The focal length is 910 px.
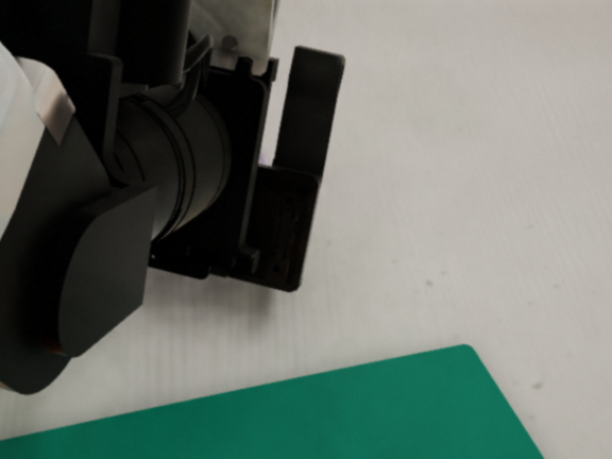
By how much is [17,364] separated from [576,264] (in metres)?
0.338

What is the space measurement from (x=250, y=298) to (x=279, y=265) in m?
0.059

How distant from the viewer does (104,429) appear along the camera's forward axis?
357 millimetres

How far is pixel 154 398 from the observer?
0.387 m

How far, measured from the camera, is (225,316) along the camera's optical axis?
1.395 ft

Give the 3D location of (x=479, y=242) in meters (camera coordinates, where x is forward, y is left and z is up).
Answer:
(0.476, -0.090, -0.007)

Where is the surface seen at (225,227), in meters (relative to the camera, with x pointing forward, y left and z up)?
(0.364, 0.032, 0.001)

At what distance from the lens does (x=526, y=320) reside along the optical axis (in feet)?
1.435

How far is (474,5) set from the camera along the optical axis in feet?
2.190

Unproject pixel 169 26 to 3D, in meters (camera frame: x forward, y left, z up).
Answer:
(0.259, 0.039, 0.058)

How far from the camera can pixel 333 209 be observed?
487 mm

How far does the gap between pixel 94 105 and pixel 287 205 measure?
0.151 m

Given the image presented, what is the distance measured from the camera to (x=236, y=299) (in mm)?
434

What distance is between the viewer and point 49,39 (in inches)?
9.11

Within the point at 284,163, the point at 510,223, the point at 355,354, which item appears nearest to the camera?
the point at 284,163

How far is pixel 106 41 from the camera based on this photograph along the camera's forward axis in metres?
0.242

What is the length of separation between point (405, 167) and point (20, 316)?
0.350 m

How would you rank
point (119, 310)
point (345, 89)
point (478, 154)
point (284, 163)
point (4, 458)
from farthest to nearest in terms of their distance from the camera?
point (345, 89), point (478, 154), point (284, 163), point (4, 458), point (119, 310)

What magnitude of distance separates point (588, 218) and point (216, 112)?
0.240 m

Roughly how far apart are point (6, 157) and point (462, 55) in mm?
483

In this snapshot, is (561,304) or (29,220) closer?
(29,220)

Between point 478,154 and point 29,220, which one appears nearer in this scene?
point 29,220
